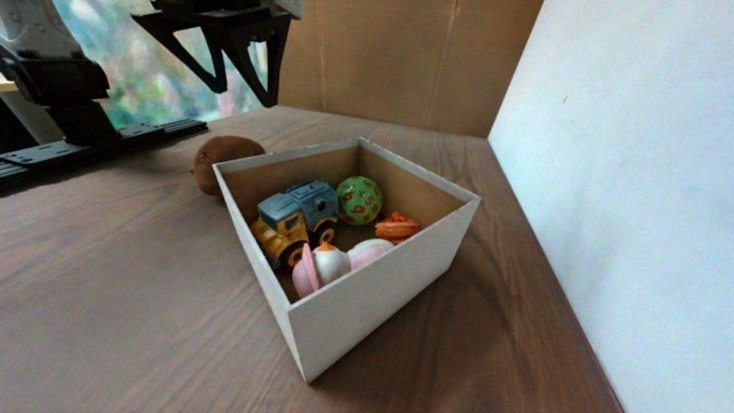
For the log: distance between the green patterned ball at (363, 193) and pixel (117, 178) in centimeters? Format: JSON
Answer:
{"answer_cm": 41.8}
Depth to the green patterned ball at (363, 193), please. Use centimeters. Format: JSON
Answer:
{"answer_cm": 26.7}
Between pixel (559, 148) and pixel (628, 222), which is further from where the shot was taken? Format: JSON
Answer:
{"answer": "pixel (559, 148)"}
How far back from the lens is pixel (117, 178) in centimeters? Format: JSON
Answer:
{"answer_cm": 35.7}
What is the depth value of pixel (402, 128) in centimeters? Format: JSON
Answer:
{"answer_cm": 72.4}
Estimate depth: pixel (79, 400). Use centimeters. Format: JSON
Answer:
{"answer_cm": 14.4}
What depth would a depth sensor at the camera report for pixel (549, 358) in centimeters? Format: JSON
Answer:
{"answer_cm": 18.8}
